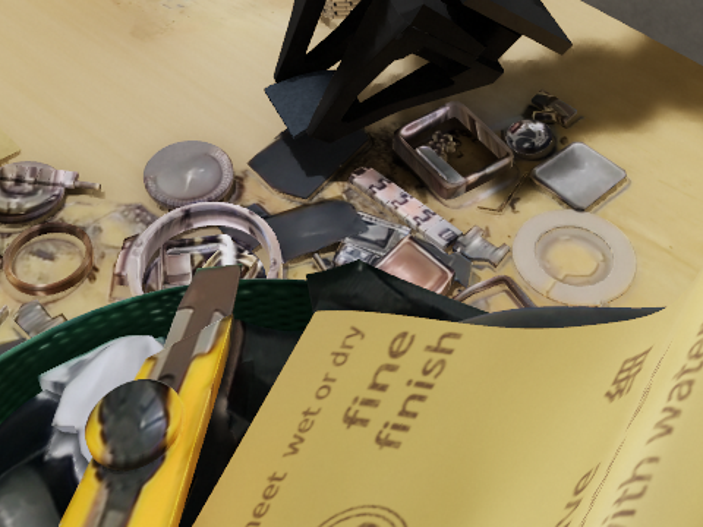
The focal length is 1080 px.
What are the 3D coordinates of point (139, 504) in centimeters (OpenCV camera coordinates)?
(-5.7, 6.5, 29.1)

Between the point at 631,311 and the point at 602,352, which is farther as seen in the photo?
the point at 631,311

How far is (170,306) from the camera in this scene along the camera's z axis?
0.375 metres

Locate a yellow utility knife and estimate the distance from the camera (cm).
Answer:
(129,438), 30.2 cm

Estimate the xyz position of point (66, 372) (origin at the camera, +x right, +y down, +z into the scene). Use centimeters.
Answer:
(-9.5, 3.6, 35.9)

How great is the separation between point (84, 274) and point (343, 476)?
19.4cm

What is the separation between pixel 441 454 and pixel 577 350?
0.142 ft

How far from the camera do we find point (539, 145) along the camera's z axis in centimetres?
48.4

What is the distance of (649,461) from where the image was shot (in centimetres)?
21.1

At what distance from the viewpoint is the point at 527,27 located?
395 mm

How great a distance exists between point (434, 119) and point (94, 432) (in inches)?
9.72

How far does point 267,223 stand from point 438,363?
170 mm

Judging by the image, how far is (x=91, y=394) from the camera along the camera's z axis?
0.347 metres

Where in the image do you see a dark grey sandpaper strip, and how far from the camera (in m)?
(303, 226), 0.455 m

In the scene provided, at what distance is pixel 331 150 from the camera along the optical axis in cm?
48.4

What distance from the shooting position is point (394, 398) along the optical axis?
0.986ft

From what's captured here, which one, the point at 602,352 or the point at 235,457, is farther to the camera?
the point at 235,457

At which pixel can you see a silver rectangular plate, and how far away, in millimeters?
[576,186], 468 millimeters

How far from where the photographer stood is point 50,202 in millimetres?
460

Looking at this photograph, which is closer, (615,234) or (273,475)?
(273,475)

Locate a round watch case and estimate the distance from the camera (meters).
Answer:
(24, 191), 0.465 meters
